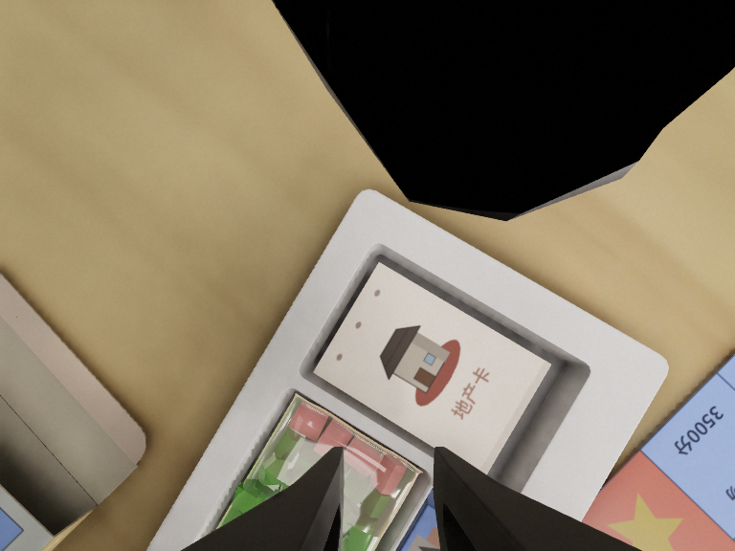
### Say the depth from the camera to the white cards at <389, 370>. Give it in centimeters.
Around 14.1 cm.

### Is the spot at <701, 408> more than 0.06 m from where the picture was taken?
Yes.

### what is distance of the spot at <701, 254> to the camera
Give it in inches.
Around 6.0 in.

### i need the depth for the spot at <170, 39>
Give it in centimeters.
Around 16.5 cm.

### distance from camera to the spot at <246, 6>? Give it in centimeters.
Around 16.4 cm.

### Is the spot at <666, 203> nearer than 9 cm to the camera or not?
No.

